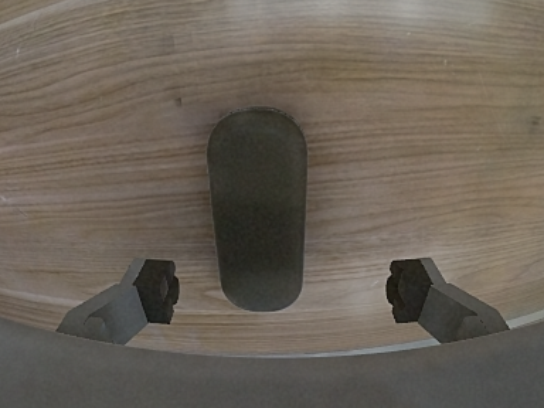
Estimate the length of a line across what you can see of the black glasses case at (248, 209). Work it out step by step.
Actual size ≈ 6.2 cm
Opposite edges: (211, 209), (306, 209)
Size in the image = 306 − 211 = 95 px
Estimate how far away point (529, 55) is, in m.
0.20
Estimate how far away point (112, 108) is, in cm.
22.0
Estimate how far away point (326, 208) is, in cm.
25.0
